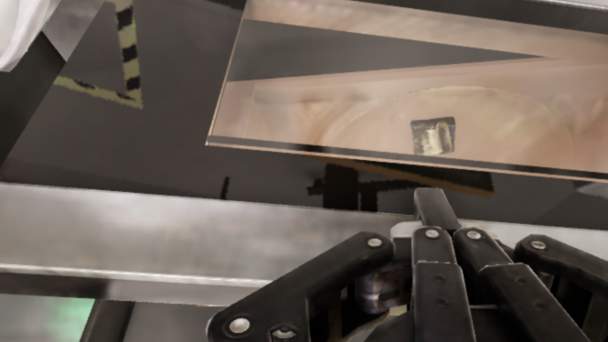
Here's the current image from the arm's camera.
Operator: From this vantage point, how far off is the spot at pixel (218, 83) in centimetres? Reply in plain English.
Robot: The camera sees the spot at pixel (218, 83) at a depth of 22.4 cm.
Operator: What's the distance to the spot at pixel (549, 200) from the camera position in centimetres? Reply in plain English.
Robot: The spot at pixel (549, 200) is at a depth of 18.4 cm.
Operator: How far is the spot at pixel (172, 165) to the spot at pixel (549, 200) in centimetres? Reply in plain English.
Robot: Straight-line distance, the spot at pixel (172, 165) to the spot at pixel (549, 200): 17.6 cm.
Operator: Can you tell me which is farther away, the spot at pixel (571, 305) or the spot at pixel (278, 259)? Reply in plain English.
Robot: Of the spot at pixel (571, 305) and the spot at pixel (278, 259), the more distant from the viewpoint is the spot at pixel (278, 259).
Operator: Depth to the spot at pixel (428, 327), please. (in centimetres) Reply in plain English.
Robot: Looking through the camera, the spot at pixel (428, 327) is about 7.8 cm away.
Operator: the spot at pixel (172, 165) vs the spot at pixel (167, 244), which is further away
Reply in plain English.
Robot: Measured from the camera, the farther of the spot at pixel (172, 165) and the spot at pixel (167, 244) is the spot at pixel (172, 165).
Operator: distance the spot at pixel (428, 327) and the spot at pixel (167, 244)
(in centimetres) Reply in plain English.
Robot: The distance separating the spot at pixel (428, 327) and the spot at pixel (167, 244) is roughly 11.6 cm.
